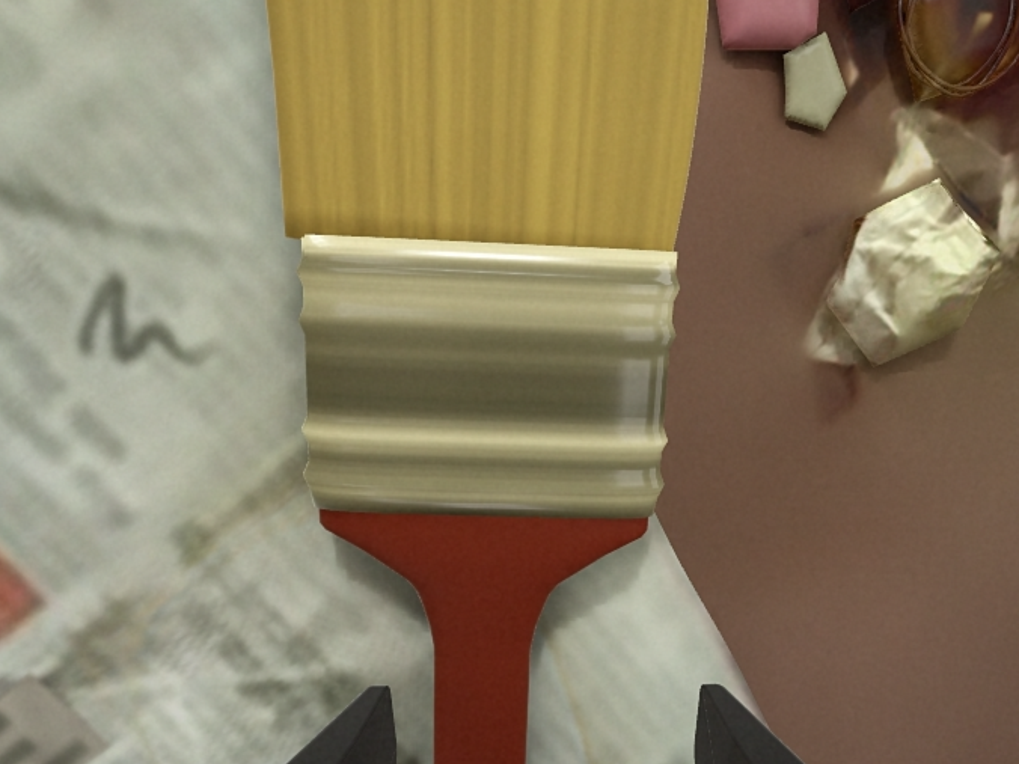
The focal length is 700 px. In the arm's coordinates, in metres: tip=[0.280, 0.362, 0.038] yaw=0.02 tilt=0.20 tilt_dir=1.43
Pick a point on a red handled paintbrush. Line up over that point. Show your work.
Red handled paintbrush: pixel (495, 155)
Going straight down, the gripper lands at: (541, 641)
Error right in the picture ≈ -0.006 m
Error up in the picture ≈ 0.079 m
Picture right, in the arm's axes = (cos(yaw), sin(yaw)) = (cos(0.02), sin(0.02)) = (1.000, 0.020)
Picture up, in the arm's axes = (-sin(yaw), cos(yaw)) = (-0.020, 1.000)
Move = error right × picture right + error up × picture up = -0.006 × (1.000, 0.020) + 0.079 × (-0.020, 1.000) = (-0.008, 0.079) m
Target = tip + move = (0.280, 0.362) + (-0.008, 0.079) = (0.272, 0.441) m
Distance to move = √((-0.008)² + 0.079²) = 0.079 m
Already lined up (within 0.02 m)? 0.079 ≥ 0.02, so no
